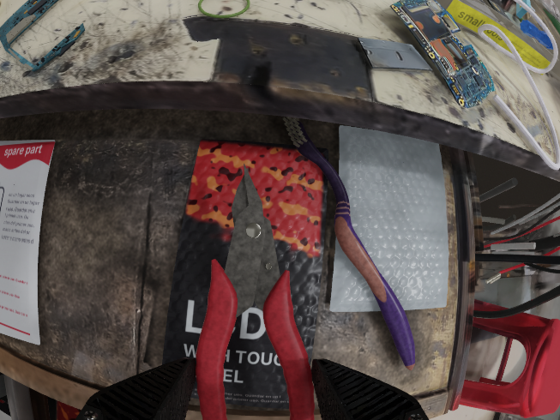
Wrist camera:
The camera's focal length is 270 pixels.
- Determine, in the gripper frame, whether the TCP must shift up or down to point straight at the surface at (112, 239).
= up
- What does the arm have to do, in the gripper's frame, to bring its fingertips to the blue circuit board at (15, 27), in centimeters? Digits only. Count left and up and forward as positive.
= 16.4, 19.5, 1.3
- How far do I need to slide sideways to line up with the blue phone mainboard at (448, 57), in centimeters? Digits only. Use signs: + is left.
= -10.7
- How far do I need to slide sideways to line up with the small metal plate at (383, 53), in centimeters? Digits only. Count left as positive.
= -6.4
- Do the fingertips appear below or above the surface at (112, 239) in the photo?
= below
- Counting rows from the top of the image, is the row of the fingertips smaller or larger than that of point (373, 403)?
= smaller
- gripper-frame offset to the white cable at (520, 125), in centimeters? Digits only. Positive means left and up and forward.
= -16.1, 12.2, 0.7
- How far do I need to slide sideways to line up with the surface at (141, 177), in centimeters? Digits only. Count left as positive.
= 8.1
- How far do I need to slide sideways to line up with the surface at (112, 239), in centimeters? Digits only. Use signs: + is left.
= 9.8
